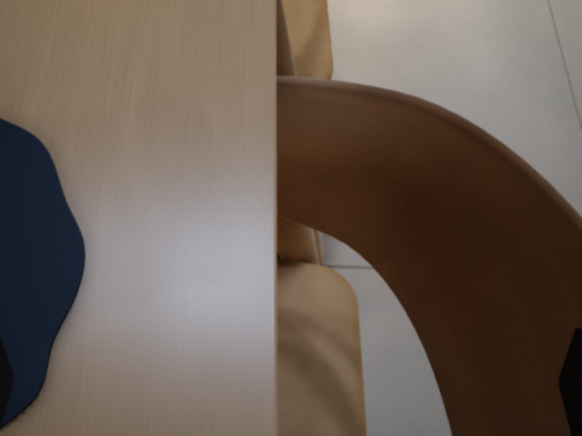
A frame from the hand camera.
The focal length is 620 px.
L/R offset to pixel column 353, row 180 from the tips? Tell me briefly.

About 42 mm right.

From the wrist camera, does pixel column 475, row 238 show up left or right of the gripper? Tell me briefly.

Right, judging by the image.

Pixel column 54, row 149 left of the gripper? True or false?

True

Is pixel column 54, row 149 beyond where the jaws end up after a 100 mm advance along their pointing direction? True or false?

True

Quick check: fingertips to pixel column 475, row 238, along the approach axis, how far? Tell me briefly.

About 236 mm.

